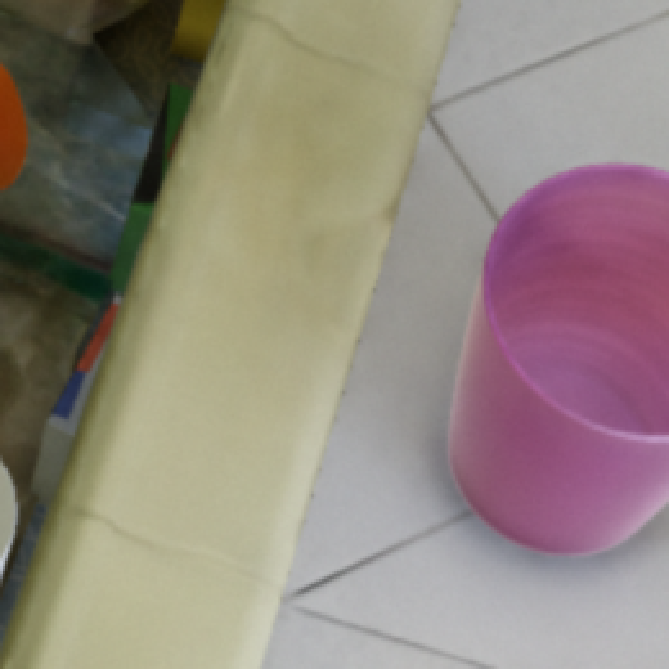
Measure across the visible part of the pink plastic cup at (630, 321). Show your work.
True size ≈ 10.0 cm
Edges: (572, 555), (668, 172)
Size in the image = sqrt((668 - 572)^2 + (555 - 172)^2) = 395 px
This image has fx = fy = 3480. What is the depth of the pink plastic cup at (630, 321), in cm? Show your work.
Distance = focal length * true size / size in the image = 3480 * 10.0 / 395 = 88.1 cm
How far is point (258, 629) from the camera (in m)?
0.840
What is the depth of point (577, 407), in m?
0.895
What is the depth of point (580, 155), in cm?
93.9
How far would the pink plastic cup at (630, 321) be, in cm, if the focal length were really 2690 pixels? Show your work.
Distance = focal length * true size / size in the image = 2690 * 10.0 / 395 = 68.1 cm
